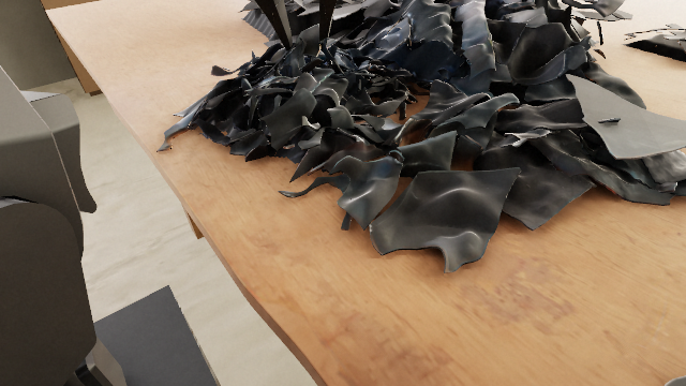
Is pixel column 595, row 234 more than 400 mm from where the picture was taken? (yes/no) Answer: No.
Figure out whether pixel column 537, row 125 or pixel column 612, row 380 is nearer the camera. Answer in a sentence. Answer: Between pixel column 612, row 380 and pixel column 537, row 125, the one that comes first in depth is pixel column 612, row 380.
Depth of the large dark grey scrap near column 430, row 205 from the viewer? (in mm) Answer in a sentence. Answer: The depth of the large dark grey scrap near column 430, row 205 is 286 mm.
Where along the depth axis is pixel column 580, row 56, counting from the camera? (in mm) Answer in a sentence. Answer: The distance between the lens and pixel column 580, row 56 is 382 mm.
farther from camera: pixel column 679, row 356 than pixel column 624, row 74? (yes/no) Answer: No.
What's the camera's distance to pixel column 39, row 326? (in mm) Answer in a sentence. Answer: Relative to the camera, pixel column 39, row 326 sits at a depth of 115 mm.
